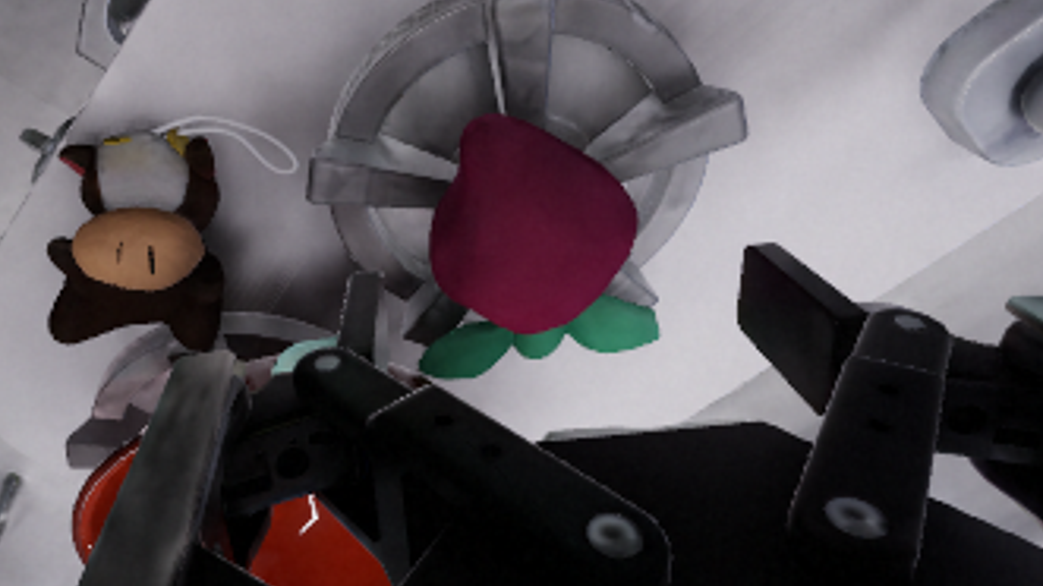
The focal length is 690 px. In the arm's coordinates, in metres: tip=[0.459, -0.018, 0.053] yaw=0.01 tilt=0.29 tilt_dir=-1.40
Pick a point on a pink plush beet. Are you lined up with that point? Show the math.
Pink plush beet: at (527, 253)
Going straight down, the gripper lands at: (539, 236)
Offset right in the image ≈ -0.003 m
Offset up in the image ≈ -0.004 m
Image right, in the arm's axes = (cos(yaw), sin(yaw)) = (cos(0.01), sin(0.01)) = (1.000, 0.010)
Image up, in the arm's axes = (-sin(yaw), cos(yaw)) = (-0.010, 1.000)
Move = offset right * image right + offset up * image up = -0.003 * (1.000, 0.010) + (-0.004) * (-0.010, 1.000) = (-0.003, -0.004) m
Goal = tip + move = (0.459, -0.018) + (-0.003, -0.004) = (0.456, -0.022) m
Length of the move = sqrt((-0.003)^2 + (-0.004)^2) = 0.005 m
Lined up (within 0.02 m)? 0.005 < 0.02, so yes
